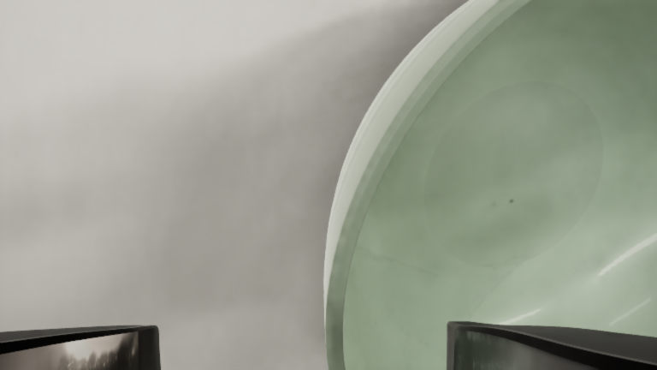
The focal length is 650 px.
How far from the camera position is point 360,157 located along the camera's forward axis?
0.109 m

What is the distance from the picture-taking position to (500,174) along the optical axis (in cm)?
17.2

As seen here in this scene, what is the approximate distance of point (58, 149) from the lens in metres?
0.144

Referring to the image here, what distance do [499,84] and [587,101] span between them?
0.027 m

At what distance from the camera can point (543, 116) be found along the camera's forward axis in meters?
0.169

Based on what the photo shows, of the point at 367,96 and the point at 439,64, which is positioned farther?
the point at 367,96

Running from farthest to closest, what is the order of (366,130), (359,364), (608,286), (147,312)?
(608,286) → (147,312) → (359,364) → (366,130)

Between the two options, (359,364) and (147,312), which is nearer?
(359,364)

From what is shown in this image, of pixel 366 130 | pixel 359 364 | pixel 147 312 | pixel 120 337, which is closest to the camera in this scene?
pixel 120 337

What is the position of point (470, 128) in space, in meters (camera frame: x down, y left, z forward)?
(-0.014, -0.036, 0.164)

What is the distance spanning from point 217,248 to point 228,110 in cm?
3.6

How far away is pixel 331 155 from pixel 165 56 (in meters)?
0.046

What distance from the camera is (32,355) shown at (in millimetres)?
66

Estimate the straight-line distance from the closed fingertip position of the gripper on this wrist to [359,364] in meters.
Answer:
0.042

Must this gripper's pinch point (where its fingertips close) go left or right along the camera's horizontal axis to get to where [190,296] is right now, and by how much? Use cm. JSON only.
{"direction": "left", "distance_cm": 3.1}

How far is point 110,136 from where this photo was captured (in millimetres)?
146

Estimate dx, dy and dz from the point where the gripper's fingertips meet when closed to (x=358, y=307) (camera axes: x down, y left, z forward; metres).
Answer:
(0.003, -0.012, 0.048)

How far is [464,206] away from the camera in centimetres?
17.3

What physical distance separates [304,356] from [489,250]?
0.060 metres

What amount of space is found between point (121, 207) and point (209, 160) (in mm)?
23

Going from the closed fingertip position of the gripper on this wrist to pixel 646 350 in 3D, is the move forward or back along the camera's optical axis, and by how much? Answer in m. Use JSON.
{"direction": "back", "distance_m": 0.052}

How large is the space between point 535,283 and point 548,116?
0.163 feet

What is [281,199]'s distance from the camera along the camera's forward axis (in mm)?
164

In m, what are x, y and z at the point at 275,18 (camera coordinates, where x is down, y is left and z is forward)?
(-0.037, 0.012, 0.146)

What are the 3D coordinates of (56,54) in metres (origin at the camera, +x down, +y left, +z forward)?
(-0.027, 0.057, 0.137)

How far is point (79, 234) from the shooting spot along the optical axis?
0.153 metres

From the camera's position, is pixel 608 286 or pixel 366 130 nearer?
pixel 366 130
